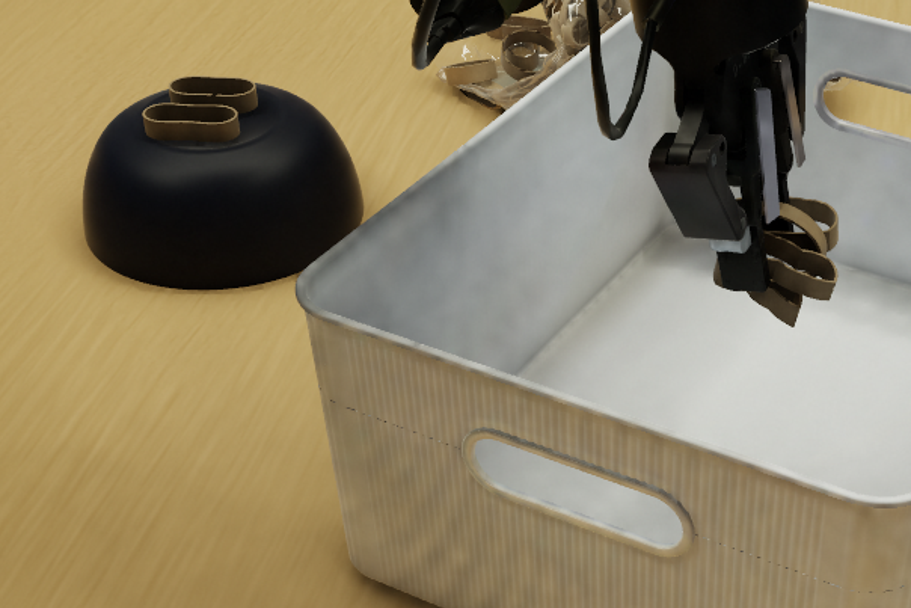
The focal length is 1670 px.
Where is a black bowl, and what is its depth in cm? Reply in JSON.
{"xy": [156, 216], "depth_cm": 95.8}
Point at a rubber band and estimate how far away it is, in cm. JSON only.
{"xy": [162, 127], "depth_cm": 96.9}
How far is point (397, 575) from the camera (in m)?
0.775
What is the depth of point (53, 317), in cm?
94.9
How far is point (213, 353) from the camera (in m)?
0.927
